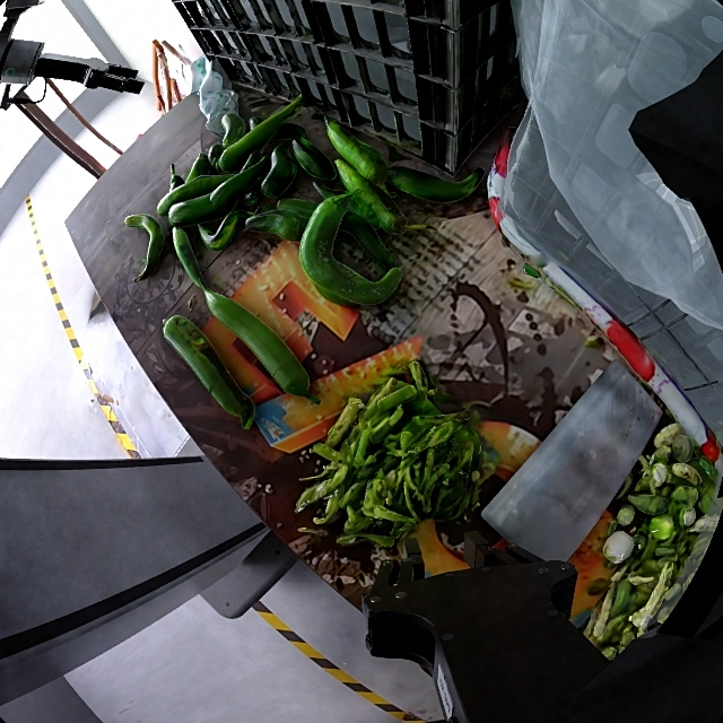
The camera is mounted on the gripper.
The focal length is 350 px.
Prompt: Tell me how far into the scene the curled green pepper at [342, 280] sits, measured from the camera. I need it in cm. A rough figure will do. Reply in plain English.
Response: The distance from the camera to the curled green pepper at [342, 280] is 27 cm.

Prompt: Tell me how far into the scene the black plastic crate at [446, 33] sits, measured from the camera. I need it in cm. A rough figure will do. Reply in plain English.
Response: The distance from the camera to the black plastic crate at [446, 33] is 14 cm.

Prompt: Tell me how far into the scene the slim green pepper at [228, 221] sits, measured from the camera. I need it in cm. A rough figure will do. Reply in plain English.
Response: The distance from the camera to the slim green pepper at [228, 221] is 31 cm.

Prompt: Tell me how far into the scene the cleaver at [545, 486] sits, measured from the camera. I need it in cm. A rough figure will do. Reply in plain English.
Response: The distance from the camera to the cleaver at [545, 486] is 23 cm.

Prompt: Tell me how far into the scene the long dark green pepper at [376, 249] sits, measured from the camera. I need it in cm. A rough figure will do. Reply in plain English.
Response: The distance from the camera to the long dark green pepper at [376, 249] is 29 cm.

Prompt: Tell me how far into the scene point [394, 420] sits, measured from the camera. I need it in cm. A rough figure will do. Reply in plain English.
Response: The distance from the camera to point [394, 420] is 25 cm.

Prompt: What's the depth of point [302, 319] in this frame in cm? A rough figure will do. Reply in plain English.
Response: The z-distance from the camera to point [302, 319] is 29 cm.

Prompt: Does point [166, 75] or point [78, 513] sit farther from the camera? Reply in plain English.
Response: Of point [166, 75] and point [78, 513], the more distant from the viewpoint is point [166, 75].

